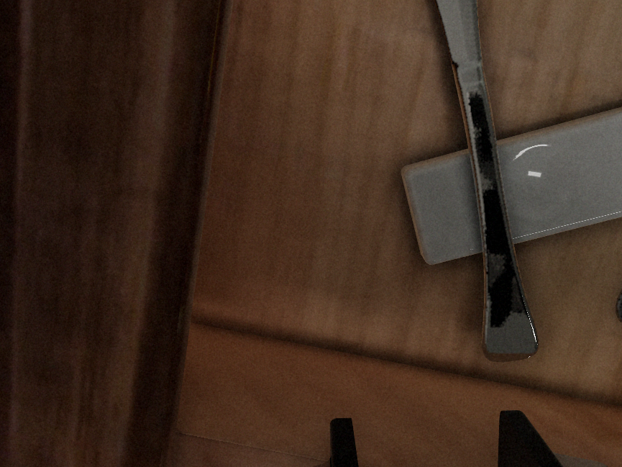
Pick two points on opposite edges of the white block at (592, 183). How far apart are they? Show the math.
True size ≈ 3.9 cm
Edges: (576, 119), (602, 221)
Size in the image = √((602 − 576)² + (221 − 119)²) = 105 px
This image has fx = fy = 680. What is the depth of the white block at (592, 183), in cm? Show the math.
Distance = focal length × true size / size in the image = 680 × 3.9 / 105 = 25.3 cm
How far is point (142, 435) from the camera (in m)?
0.193
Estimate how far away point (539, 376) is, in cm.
29.5
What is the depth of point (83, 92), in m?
0.165
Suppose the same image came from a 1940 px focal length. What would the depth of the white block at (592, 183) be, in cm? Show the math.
Distance = focal length × true size / size in the image = 1940 × 3.9 / 105 = 72.1 cm
